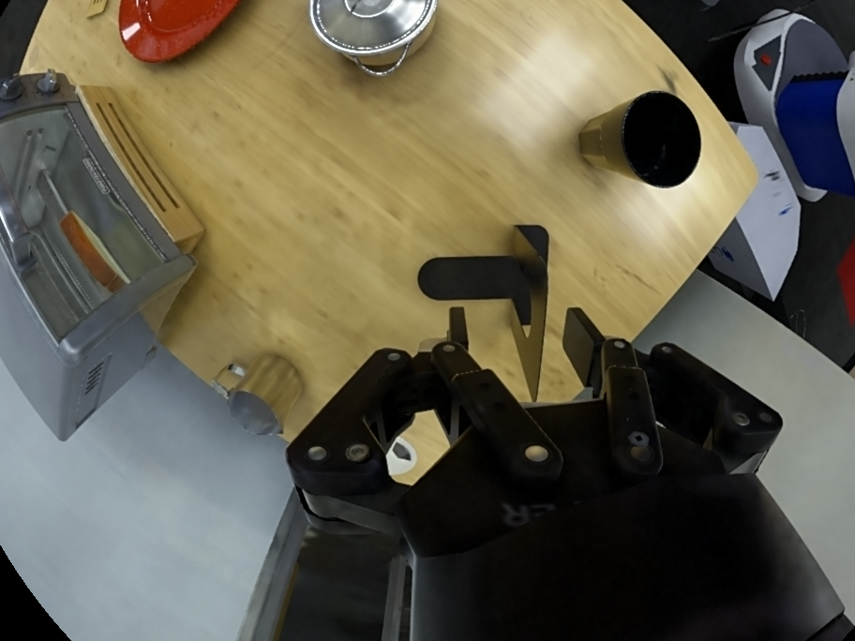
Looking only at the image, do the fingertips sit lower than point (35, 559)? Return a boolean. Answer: False.
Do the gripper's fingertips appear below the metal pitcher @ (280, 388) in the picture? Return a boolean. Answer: False.
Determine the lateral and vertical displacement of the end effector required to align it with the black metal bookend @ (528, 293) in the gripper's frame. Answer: 5.6 centimeters right / 7.0 centimeters down.
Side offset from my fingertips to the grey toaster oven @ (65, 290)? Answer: 36.0 centimeters left.
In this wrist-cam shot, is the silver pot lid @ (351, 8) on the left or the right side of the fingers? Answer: Left.
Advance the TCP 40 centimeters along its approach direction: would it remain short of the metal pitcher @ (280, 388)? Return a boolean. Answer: False
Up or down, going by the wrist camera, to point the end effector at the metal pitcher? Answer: Down.
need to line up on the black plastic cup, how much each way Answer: 15.8 centimeters right / 10.3 centimeters up.
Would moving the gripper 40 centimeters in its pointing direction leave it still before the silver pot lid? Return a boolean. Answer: False
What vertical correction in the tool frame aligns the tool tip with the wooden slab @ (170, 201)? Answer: 5.8 centimeters up.
